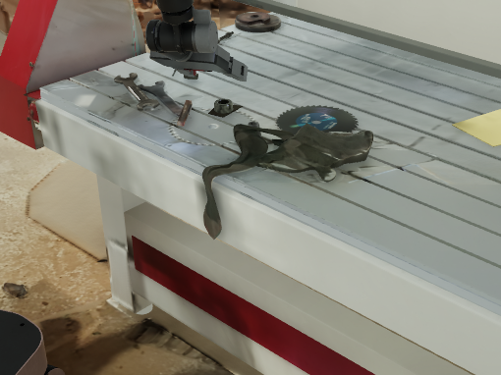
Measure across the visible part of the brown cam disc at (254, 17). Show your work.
Actual span ≈ 10.7 cm
Opposite edges: (235, 20), (270, 16)
Apparent span = √((270 - 235)² + (20 - 16)²) = 35 px
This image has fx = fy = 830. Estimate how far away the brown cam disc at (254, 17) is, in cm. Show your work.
Depth = focal length · actual span / apparent span = 830 · 10.7 / 35 = 253.7 cm
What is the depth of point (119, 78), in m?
2.112
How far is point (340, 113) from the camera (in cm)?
195.1
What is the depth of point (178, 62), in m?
1.718
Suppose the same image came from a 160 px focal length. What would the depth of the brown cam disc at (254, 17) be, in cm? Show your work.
Depth = focal length · actual span / apparent span = 160 · 10.7 / 35 = 48.9 cm
